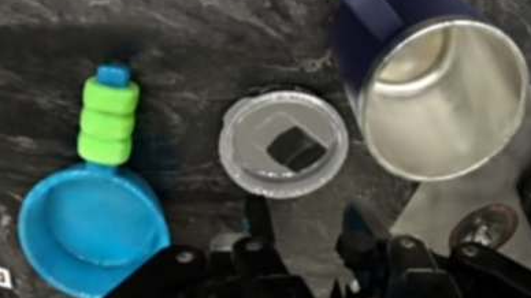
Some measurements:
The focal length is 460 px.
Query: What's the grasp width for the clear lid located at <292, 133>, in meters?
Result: That'd be about 0.089m.
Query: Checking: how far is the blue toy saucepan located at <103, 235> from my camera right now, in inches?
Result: Estimated at 14.9in.
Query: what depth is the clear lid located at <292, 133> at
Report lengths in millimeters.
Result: 320mm or so.
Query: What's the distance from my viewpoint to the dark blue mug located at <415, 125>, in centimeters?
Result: About 25.9cm from the camera.
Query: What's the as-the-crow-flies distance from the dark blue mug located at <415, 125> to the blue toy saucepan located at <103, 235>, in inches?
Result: It comes to 10.2in.
